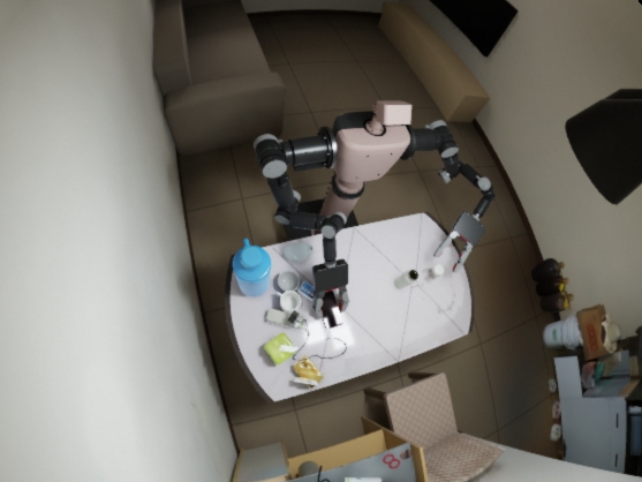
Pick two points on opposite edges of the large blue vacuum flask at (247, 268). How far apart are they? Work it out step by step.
Real span: about 14.0 cm
Edges: (232, 268), (270, 268)
Span in pixels = 270 - 232 = 38 px
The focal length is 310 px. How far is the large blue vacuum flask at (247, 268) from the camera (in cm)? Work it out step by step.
Distance from the camera = focal length * real span / span in pixels = 310 * 14.0 / 38 = 114.2 cm
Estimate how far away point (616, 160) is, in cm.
18.5
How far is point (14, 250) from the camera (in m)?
0.346
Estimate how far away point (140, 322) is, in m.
0.864
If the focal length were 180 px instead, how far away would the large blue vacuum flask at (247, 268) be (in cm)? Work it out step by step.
Distance from the camera = focal length * real span / span in pixels = 180 * 14.0 / 38 = 66.3 cm
